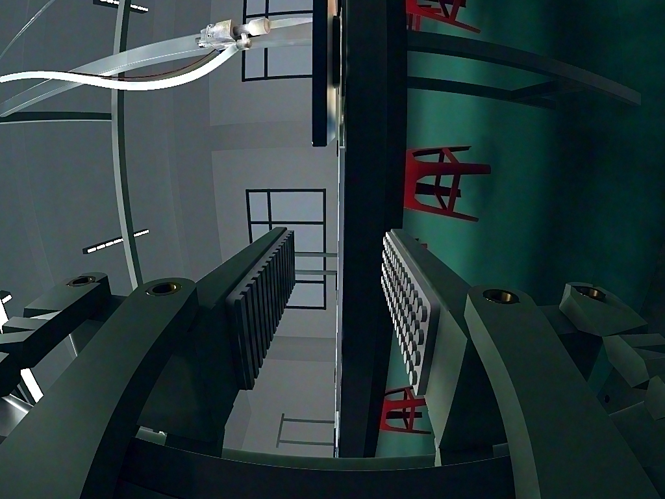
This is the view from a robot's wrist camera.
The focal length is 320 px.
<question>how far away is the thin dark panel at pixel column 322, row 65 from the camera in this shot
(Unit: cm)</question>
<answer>approx. 14.4 centimetres</answer>
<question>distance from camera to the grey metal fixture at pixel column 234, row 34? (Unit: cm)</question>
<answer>approx. 40.5 centimetres</answer>
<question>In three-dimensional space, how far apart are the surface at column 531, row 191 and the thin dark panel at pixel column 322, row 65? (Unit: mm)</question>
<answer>approx. 1175 millimetres</answer>
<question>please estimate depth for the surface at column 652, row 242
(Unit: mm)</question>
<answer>approx. 469 millimetres</answer>
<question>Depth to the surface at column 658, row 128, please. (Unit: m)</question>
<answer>approx. 0.411 metres</answer>
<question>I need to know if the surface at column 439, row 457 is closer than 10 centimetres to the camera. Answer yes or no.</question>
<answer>yes</answer>
